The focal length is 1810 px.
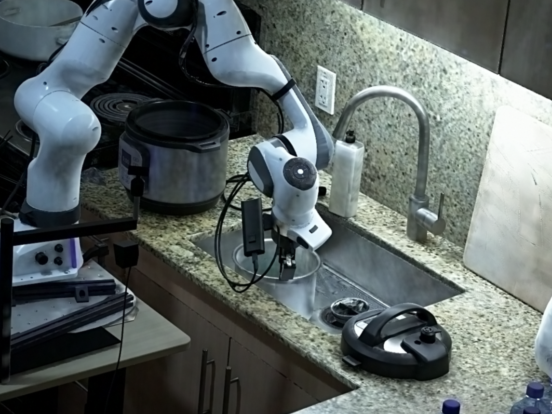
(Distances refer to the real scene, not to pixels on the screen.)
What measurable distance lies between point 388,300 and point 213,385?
18.43 inches

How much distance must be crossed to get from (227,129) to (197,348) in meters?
0.514

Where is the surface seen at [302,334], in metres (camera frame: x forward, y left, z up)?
(3.696, -0.053, -0.260)

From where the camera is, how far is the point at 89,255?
3996mm

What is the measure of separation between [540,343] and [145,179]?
1032 millimetres

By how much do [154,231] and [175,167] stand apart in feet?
0.495

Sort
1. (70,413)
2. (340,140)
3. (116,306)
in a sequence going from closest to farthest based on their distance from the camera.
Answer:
(116,306) → (340,140) → (70,413)

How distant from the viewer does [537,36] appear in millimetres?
3378

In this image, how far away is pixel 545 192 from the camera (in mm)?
3827

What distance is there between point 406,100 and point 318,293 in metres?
0.510

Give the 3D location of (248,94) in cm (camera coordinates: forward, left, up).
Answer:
(457.1, 6.9, 28.3)

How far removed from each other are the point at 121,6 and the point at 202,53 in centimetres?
19.0

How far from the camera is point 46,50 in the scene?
4.757 meters

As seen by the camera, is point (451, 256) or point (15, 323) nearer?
point (15, 323)

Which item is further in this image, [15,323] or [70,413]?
[70,413]

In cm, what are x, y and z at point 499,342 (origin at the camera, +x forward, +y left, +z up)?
(373.5, -46.1, -27.9)

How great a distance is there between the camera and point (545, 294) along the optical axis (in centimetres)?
384.9

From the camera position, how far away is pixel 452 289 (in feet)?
13.075

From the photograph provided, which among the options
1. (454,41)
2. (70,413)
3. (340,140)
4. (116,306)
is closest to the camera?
(454,41)

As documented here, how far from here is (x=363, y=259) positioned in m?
4.198

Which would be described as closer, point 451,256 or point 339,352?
point 339,352

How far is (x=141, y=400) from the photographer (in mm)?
4233

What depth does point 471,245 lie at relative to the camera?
4.009 meters
